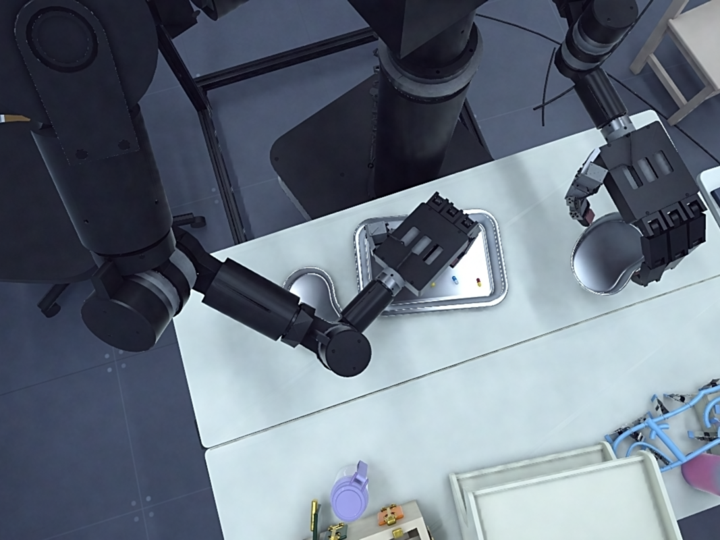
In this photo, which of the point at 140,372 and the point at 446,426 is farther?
the point at 140,372

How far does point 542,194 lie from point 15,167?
4.551ft

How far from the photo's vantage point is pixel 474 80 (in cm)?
195.0

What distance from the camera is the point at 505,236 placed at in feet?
3.437

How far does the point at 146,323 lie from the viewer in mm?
594

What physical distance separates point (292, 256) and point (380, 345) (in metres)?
0.263

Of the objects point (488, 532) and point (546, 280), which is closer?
point (488, 532)

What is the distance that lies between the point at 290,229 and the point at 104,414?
43.72 inches

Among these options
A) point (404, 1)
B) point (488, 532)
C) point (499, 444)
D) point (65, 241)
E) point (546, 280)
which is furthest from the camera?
point (65, 241)

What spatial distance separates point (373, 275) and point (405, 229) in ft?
0.642

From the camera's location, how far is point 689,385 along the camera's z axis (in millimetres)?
975

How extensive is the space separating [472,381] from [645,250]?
39.2cm

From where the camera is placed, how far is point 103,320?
23.89 inches

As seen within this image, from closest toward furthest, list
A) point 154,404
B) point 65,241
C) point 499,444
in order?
point 499,444 → point 65,241 → point 154,404

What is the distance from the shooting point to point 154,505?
1604 millimetres

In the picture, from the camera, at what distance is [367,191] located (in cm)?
141.8

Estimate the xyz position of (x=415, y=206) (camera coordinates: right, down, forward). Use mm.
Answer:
(120, -138, 1065)

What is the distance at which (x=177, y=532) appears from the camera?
5.200 ft

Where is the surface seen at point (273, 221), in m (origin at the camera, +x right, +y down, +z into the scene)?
(-0.321, -0.182, 1.824)

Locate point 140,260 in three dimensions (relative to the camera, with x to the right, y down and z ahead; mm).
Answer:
(-261, -12, 584)

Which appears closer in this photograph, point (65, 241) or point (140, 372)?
point (65, 241)

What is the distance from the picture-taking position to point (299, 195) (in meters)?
1.417

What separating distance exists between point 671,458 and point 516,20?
5.725ft
